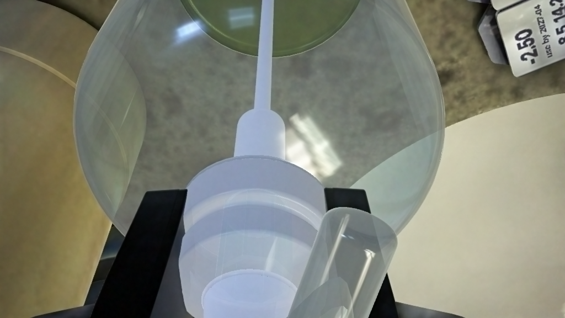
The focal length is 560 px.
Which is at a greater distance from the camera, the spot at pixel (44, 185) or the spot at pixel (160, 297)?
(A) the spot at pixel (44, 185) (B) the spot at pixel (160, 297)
A
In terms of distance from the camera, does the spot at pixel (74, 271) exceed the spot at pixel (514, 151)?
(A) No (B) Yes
A
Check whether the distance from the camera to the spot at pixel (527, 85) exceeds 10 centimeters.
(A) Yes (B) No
A
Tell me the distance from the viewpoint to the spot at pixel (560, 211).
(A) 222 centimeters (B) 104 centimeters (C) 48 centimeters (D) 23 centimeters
C
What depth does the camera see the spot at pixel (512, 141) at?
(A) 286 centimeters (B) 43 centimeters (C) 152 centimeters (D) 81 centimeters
B
